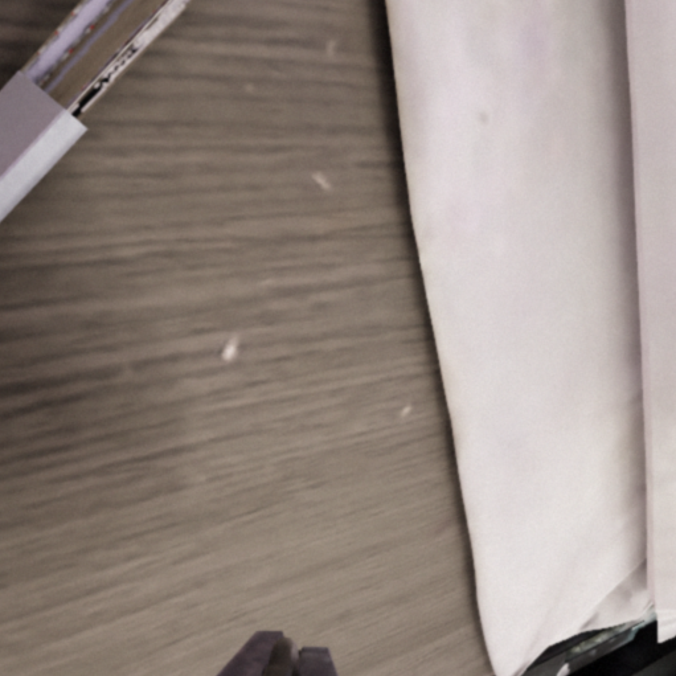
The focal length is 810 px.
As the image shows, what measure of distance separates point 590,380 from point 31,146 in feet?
0.508

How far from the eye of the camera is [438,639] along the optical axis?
0.733 feet

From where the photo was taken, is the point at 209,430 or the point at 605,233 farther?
the point at 605,233

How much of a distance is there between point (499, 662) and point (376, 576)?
70mm

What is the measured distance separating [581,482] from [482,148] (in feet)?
0.365

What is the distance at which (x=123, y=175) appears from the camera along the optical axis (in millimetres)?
118

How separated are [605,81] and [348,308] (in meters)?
0.067

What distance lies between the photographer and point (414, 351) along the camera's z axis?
0.169 meters

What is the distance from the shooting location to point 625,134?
6.60 inches

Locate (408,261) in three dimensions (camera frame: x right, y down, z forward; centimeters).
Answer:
(1.4, -1.5, 15.8)

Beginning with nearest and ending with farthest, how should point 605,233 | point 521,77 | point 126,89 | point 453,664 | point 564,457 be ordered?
point 126,89 < point 521,77 < point 605,233 < point 564,457 < point 453,664

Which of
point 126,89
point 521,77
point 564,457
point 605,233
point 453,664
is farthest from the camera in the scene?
point 453,664

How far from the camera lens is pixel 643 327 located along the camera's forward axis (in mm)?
183

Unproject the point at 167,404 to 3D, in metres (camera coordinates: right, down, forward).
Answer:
(-0.029, 0.011, 0.139)

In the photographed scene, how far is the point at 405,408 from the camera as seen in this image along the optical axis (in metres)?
0.175

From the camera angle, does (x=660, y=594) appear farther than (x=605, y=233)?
Yes

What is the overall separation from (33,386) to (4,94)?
0.047 meters

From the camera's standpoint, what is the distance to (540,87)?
0.488ft

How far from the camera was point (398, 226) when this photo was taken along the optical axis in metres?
0.153

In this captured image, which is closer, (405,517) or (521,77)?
(521,77)

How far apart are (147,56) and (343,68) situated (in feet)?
0.110

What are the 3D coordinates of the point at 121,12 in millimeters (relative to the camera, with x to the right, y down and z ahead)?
(-25, -38, 95)

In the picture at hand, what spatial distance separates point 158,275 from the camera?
0.128 m
